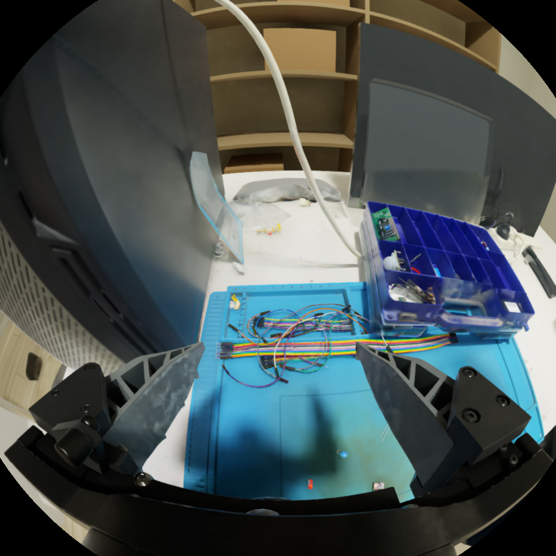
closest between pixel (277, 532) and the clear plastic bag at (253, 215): pixel (277, 532)
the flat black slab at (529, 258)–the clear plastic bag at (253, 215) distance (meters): 0.70
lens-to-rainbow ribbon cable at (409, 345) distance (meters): 0.23
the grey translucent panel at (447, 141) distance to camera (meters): 0.27
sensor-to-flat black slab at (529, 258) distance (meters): 0.33
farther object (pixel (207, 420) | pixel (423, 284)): pixel (423, 284)
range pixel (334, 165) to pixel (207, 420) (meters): 1.46
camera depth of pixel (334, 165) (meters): 1.30
